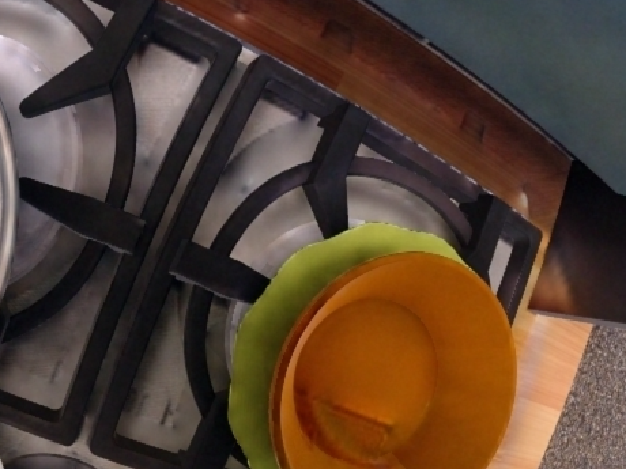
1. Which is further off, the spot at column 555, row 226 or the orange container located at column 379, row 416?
Of the spot at column 555, row 226 and the orange container located at column 379, row 416, the one farther from the camera is the spot at column 555, row 226.
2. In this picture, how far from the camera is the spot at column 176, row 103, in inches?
Seen from the camera, the spot at column 176, row 103 lies at a depth of 6.3 in.
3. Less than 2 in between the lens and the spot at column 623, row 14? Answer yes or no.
No
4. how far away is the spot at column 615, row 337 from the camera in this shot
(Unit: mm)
From the lens, the spot at column 615, row 337 is about 1050 mm away.
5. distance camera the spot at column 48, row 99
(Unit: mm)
Looking through the camera, the spot at column 48, row 99 is about 127 mm away.
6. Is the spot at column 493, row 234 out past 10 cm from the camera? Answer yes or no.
Yes
